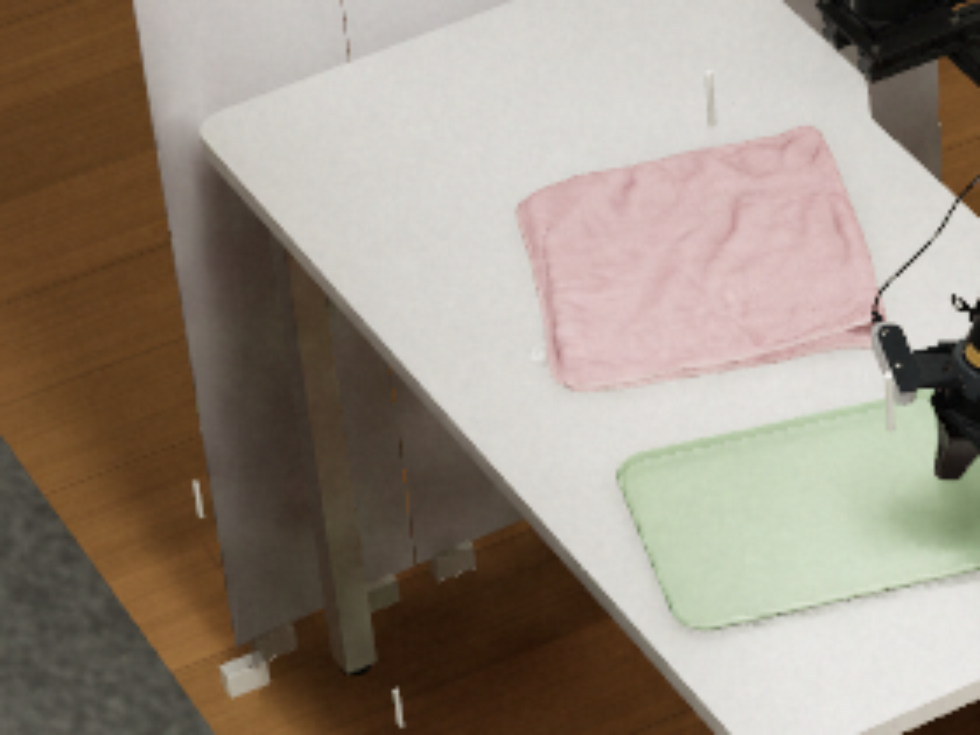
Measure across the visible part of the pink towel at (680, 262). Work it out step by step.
Physical size ≈ 33.0 cm
Edge pixels: (536, 287), (864, 232)
Size in the image = √((864 − 536)² + (287 − 232)²) = 333 px
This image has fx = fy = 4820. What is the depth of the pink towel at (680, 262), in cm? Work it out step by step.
Depth = focal length × physical size / size in the image = 4820 × 33.0 / 333 = 477.7 cm
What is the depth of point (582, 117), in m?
5.00
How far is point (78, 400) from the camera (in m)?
5.92
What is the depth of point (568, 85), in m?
5.04
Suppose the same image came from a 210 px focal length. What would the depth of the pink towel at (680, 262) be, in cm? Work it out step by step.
Depth = focal length × physical size / size in the image = 210 × 33.0 / 333 = 20.8 cm
